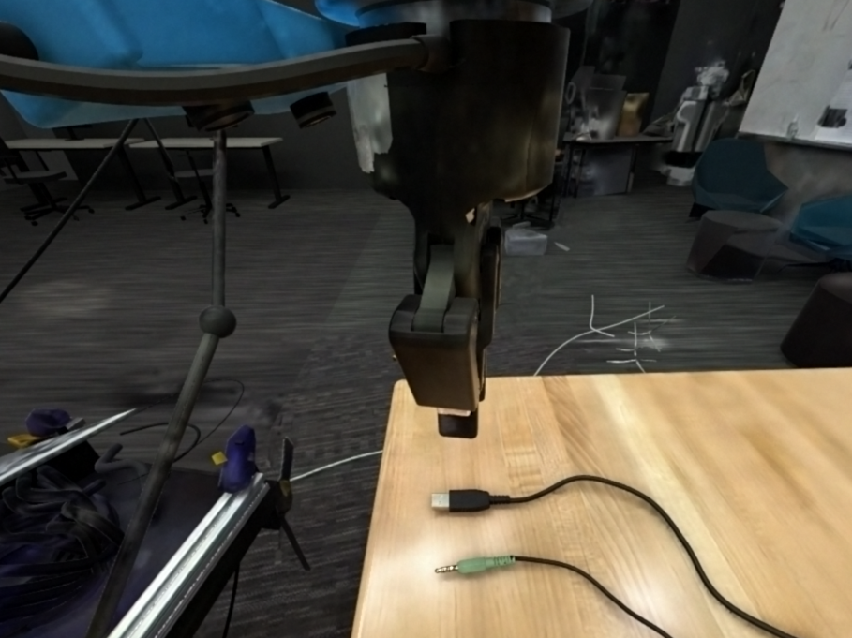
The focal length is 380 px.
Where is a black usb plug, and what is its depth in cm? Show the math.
Pixel: (477, 504)
Endpoints: (432, 500), (509, 500)
Size in the image = 509 - 432 = 77 px
Actual size ~ 5.7 cm
Distance = focal length * actual size / size in the image = 380 * 5.7 / 77 = 28.1 cm
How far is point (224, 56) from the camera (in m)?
0.101
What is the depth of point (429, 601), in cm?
23.1
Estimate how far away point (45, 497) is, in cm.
37.0
